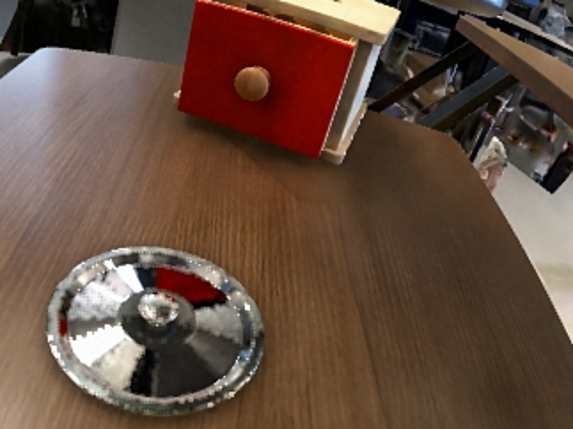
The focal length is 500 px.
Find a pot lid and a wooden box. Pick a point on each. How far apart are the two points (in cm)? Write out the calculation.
Pot lid: pixel (158, 300), depth ≈ 21.5 cm
Wooden box: pixel (245, 59), depth ≈ 32.8 cm
Offset across the image ≈ 16.4 cm
Depth offset = 32.8 - 21.5 = 11.3 cm
Straight-line distance = √(offset across the image² + depth offset²) = √(16.4² + 11.3²) = 19.9 cm
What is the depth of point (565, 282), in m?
1.628
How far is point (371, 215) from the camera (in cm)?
33.0
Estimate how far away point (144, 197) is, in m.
0.294
